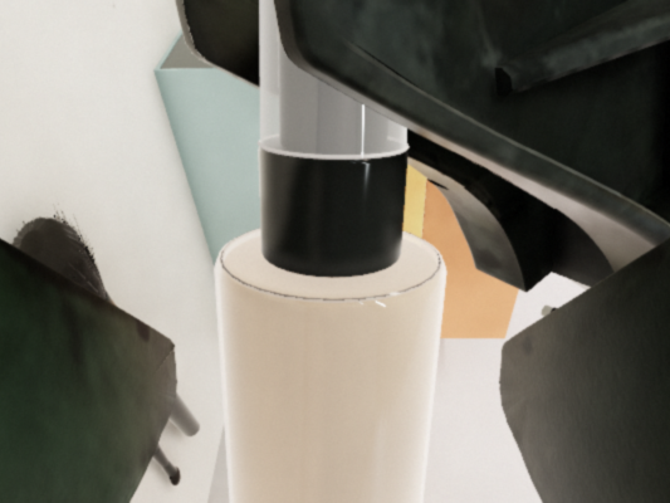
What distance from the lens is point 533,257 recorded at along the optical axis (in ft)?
0.485

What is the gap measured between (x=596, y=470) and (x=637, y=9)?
66 mm

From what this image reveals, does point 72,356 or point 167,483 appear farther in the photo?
point 167,483

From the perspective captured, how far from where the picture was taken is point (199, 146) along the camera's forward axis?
0.311 m

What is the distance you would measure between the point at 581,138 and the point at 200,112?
0.245 m

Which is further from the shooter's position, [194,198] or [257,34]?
[194,198]

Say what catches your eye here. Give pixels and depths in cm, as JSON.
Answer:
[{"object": "foundation bottle", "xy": [373, 326], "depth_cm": 7.1}]

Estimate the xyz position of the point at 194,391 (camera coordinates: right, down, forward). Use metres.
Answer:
(-0.091, 0.091, 0.343)

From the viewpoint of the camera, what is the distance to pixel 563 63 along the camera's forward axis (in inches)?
2.79

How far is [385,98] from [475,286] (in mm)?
338

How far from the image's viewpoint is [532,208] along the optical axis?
5.51 inches

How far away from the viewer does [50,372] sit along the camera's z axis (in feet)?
0.200

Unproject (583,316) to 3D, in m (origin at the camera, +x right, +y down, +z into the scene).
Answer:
(0.032, 0.008, 0.067)

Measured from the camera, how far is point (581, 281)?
14.9cm

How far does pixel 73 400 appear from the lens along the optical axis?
6.6 centimetres

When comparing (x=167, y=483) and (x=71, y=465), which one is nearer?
(x=71, y=465)

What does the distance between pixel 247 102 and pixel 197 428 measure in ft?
0.629

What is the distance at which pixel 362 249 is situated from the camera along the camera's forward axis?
7.4cm
